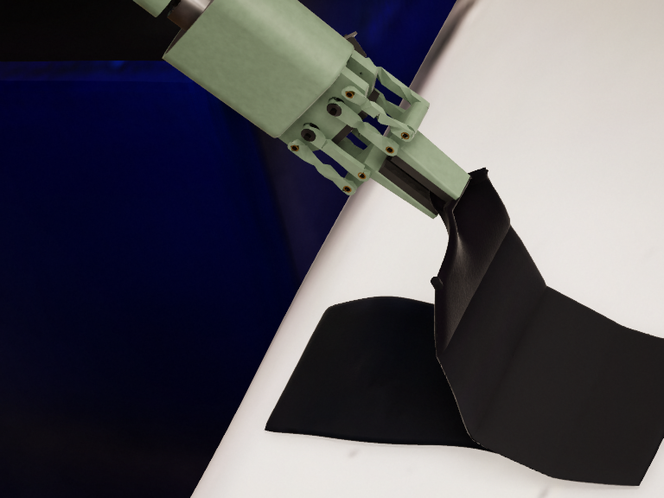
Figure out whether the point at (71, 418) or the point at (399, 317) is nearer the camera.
the point at (399, 317)
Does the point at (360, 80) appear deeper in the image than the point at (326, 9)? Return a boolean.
false
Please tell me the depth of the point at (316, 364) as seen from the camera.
about 1.84 m
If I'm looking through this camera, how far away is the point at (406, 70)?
about 2.49 m
